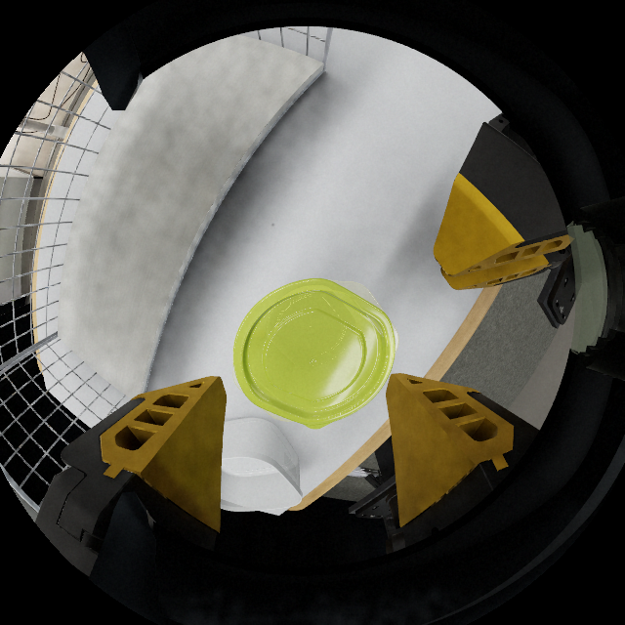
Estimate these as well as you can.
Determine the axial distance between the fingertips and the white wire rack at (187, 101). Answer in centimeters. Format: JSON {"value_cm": 12.4}
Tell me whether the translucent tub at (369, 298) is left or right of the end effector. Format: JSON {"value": "right"}
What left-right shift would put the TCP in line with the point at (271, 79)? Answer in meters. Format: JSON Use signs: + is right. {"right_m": -0.025}
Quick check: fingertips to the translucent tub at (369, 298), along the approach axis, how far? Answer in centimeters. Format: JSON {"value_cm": 5.4}
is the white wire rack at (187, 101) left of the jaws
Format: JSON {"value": true}
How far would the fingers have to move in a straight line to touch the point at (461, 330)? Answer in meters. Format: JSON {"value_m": 0.226}
